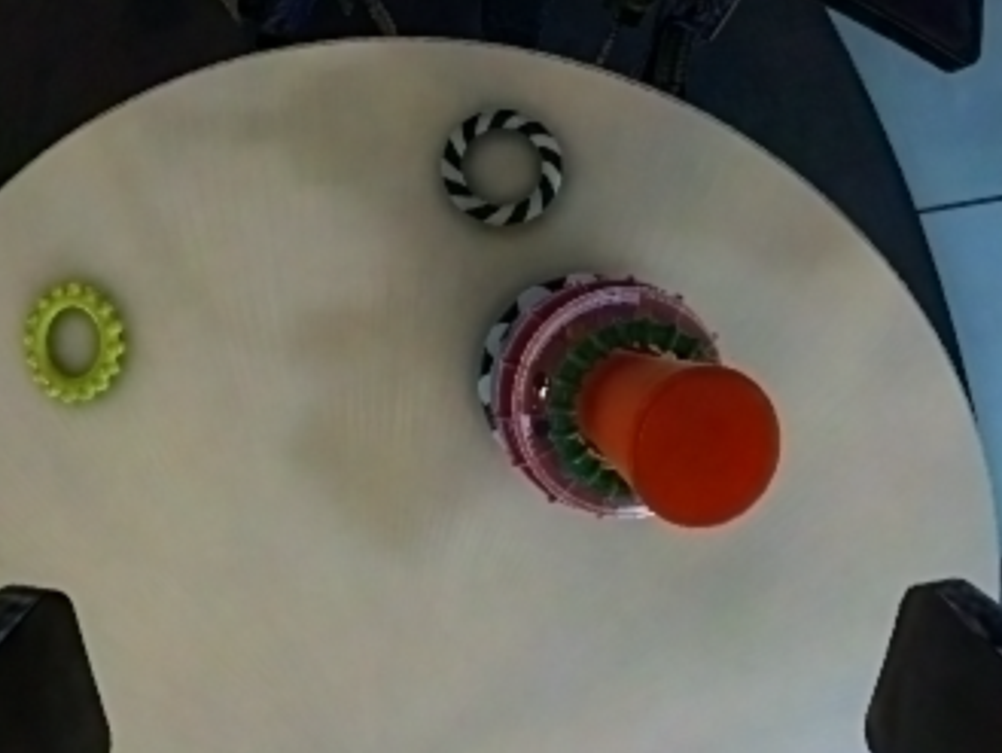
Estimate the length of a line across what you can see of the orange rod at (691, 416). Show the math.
Actual size ≈ 3.7 cm
Endpoints: (627, 481), (736, 372)
Size in the image = √((736 − 627)² + (481 − 372)²) = 154 px
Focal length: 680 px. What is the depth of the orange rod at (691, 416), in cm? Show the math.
Distance = focal length × actual size / size in the image = 680 × 3.7 / 154 = 16.3 cm
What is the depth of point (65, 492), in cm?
36.4
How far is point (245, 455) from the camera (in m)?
0.357
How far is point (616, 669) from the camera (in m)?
0.372
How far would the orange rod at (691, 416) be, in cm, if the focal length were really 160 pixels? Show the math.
Distance = focal length × actual size / size in the image = 160 × 3.7 / 154 = 3.8 cm
